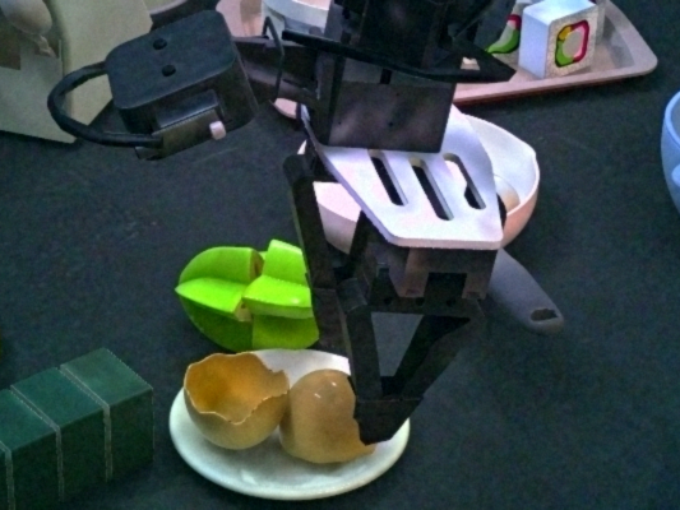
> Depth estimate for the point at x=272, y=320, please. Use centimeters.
92.0
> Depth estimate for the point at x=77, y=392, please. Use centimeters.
84.5
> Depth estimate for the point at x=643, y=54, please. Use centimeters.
116.4
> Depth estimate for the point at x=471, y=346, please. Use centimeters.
94.7
